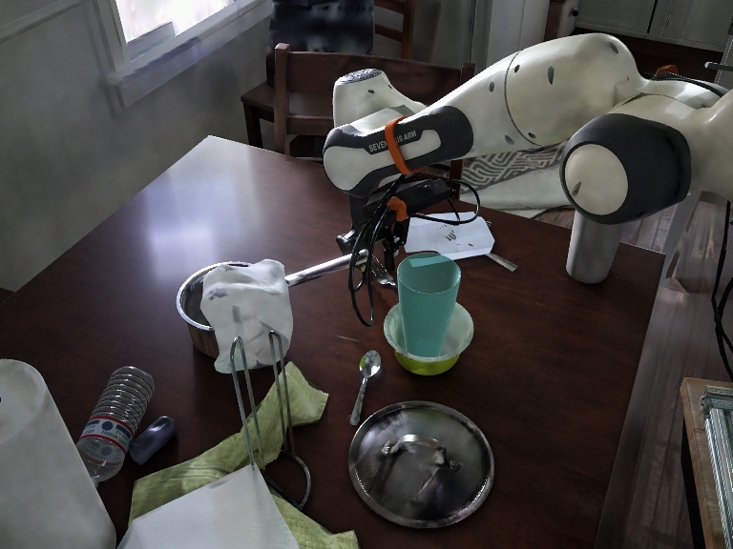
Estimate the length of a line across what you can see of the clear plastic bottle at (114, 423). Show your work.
True span ≈ 6.2 cm
Endpoints: (92, 412), (134, 433)
Apparent span = √((134 - 92)² + (433 - 412)²) = 47 px
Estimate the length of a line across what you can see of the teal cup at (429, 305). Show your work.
True span ≈ 7.7 cm
Endpoints: (400, 305), (455, 305)
Apparent span = 455 - 400 = 55 px
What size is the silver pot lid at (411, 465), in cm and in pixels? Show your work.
True span ≈ 19.2 cm
Endpoints: (348, 465), (494, 465)
Apparent span = 494 - 348 = 146 px
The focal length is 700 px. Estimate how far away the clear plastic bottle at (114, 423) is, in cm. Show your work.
Distance = focal length × true span / apparent span = 700 × 6.2 / 47 = 92.3 cm
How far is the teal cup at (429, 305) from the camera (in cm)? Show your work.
Distance = focal length × true span / apparent span = 700 × 7.7 / 55 = 98.0 cm
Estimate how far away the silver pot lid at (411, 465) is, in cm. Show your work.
Distance = focal length × true span / apparent span = 700 × 19.2 / 146 = 92.1 cm
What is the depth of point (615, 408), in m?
1.00
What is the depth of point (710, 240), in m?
2.47
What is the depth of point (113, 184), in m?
2.11
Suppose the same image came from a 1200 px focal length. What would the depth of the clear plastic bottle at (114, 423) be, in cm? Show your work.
Distance = focal length × true span / apparent span = 1200 × 6.2 / 47 = 158.3 cm
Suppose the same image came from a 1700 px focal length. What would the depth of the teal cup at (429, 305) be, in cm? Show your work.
Distance = focal length × true span / apparent span = 1700 × 7.7 / 55 = 238.0 cm
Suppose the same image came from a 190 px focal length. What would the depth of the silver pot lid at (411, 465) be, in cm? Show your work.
Distance = focal length × true span / apparent span = 190 × 19.2 / 146 = 25.0 cm
